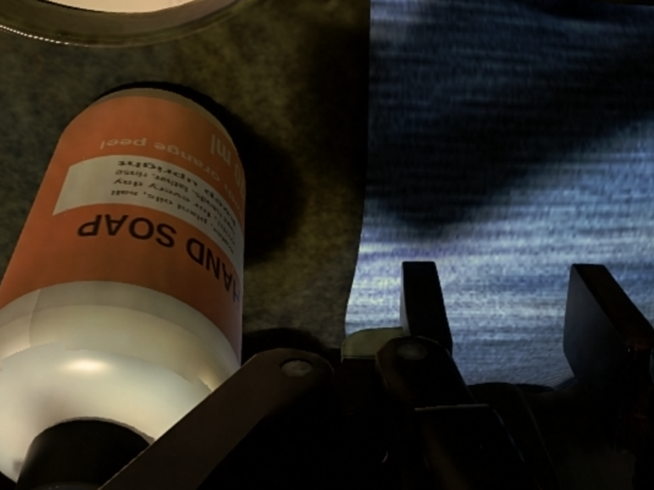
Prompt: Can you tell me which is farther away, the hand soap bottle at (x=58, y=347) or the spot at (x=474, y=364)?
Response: The spot at (x=474, y=364)

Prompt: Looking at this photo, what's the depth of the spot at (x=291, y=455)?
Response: Approx. 120 millimetres

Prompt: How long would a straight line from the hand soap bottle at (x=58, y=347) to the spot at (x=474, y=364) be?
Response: Approx. 211 millimetres

